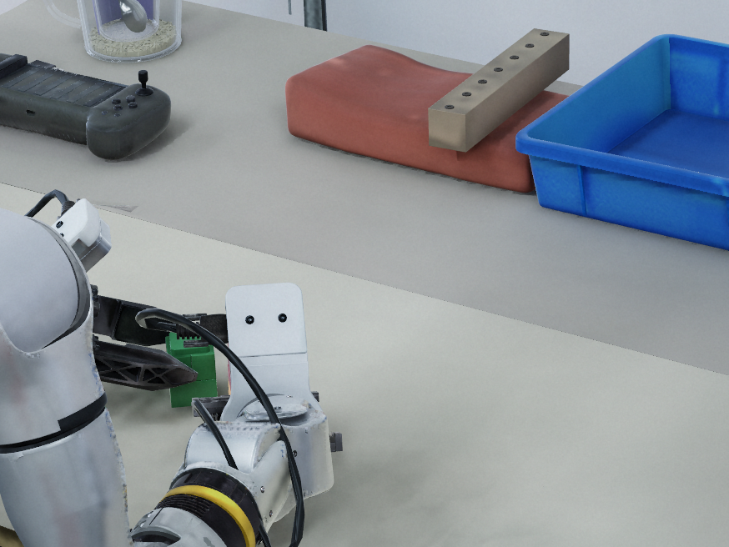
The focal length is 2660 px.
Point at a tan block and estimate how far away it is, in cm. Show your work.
Pixel: (510, 75)
Endpoints: (481, 67), (515, 111)
Size in pixels = √((515 − 481)² + (111 − 67)²) = 56 px
Physical size ≈ 4.4 cm
Distance from the camera = focal length × physical size ÷ size in pixels = 2660 × 4.4 ÷ 56 = 209.0 cm
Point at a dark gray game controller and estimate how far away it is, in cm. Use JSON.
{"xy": [143, 114], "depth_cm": 217.1}
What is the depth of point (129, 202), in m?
2.102
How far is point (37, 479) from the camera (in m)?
1.358
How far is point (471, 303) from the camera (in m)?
1.910
